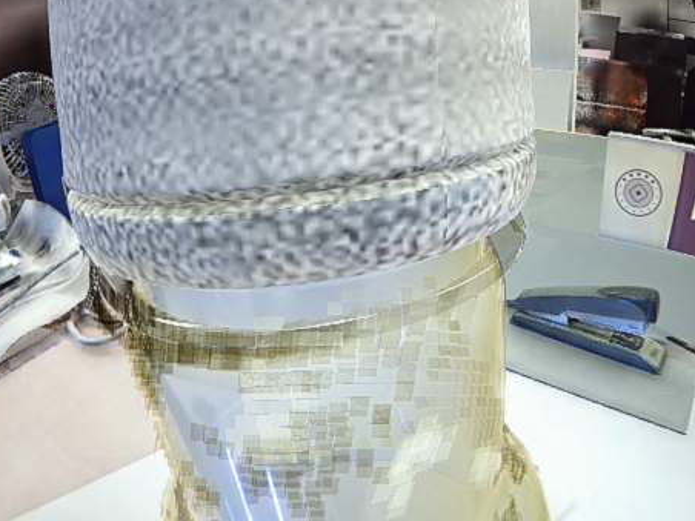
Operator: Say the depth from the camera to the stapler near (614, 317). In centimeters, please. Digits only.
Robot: 32.6
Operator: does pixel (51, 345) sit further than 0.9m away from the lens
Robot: No.
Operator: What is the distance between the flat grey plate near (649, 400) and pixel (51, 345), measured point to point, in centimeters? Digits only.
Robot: 55.2
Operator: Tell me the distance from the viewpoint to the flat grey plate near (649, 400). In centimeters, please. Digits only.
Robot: 28.5
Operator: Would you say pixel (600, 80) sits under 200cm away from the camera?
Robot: Yes.
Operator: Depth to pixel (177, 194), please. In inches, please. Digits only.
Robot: 1.0
